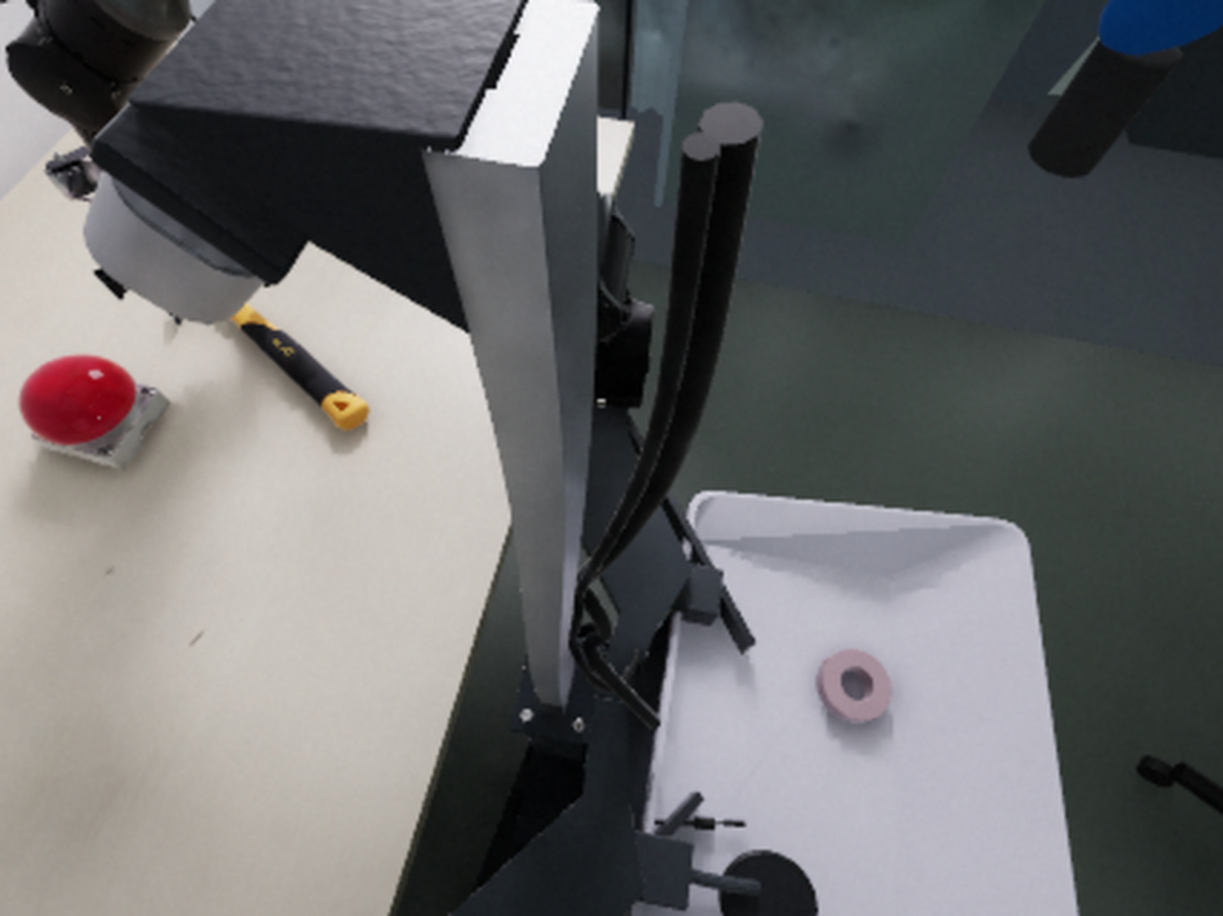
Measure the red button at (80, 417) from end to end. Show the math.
Real size ≈ 9.7 cm
Endpoints: (59, 450), (117, 363)
Apparent size = √((117 − 59)² + (450 − 363)²) = 105 px
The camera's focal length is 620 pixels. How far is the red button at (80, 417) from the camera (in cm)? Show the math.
Depth = focal length × real size / apparent size = 620 × 9.7 / 105 = 57.3 cm
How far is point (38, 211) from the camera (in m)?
0.725
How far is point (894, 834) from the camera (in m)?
0.497
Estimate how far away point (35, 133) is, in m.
0.753
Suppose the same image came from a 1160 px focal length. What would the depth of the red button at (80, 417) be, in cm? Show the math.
Depth = focal length × real size / apparent size = 1160 × 9.7 / 105 = 107.2 cm
